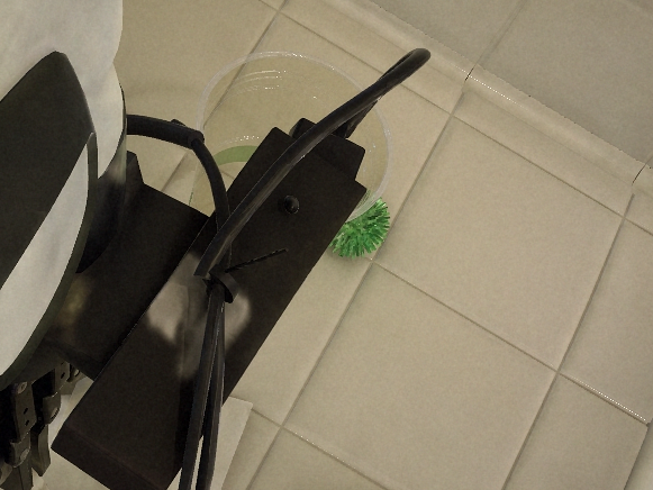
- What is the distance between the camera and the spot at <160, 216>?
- I'd estimate 23.1 inches.
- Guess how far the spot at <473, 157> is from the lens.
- It's 39.5 inches away.
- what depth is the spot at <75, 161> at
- The spot at <75, 161> sits about 17.8 inches away.
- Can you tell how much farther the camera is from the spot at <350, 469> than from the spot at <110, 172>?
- Close to 13.6 inches.
